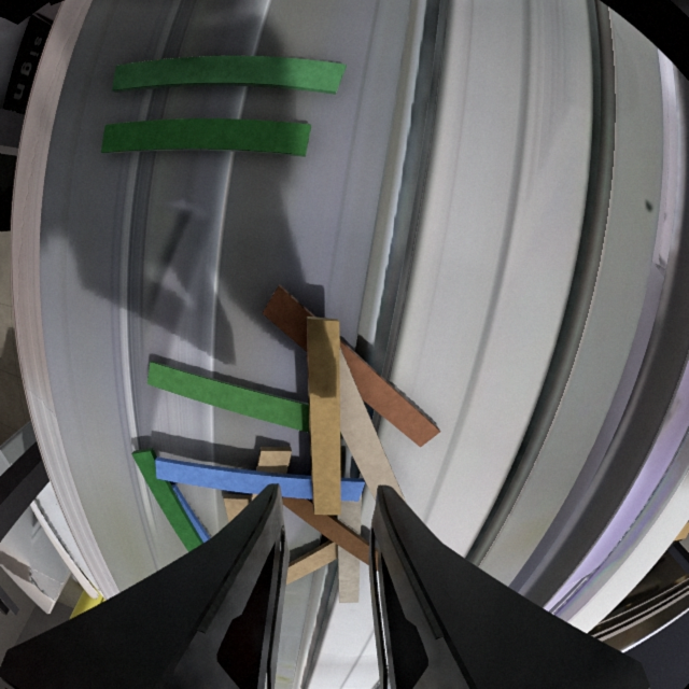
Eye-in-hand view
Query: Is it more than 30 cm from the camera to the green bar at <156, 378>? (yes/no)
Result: no
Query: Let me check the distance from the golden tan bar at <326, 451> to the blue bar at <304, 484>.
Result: Somewhere around 2.2 cm.
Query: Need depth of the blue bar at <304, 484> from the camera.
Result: 13.3 cm from the camera.
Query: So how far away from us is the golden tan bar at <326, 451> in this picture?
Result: The depth is 12.4 cm.
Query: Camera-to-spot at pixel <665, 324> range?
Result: Roughly 13.3 cm.
